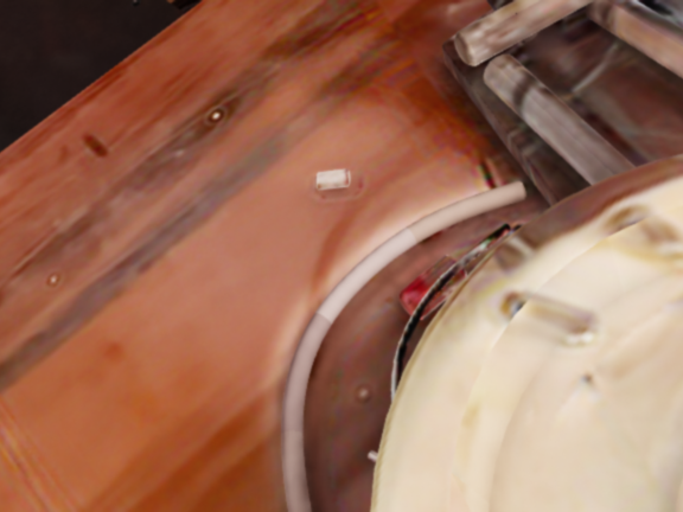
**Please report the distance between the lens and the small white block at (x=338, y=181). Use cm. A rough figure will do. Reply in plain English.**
The depth is 30 cm.

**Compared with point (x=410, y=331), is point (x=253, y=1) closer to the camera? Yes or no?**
no

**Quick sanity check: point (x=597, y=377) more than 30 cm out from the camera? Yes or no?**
no

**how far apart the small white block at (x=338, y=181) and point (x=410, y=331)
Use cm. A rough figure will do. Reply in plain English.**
Best guess: 7 cm.

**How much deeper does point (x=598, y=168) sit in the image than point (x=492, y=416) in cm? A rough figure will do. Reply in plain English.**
Point (x=598, y=168) is farther by 6 cm.

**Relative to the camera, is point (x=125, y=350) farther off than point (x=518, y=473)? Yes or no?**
yes

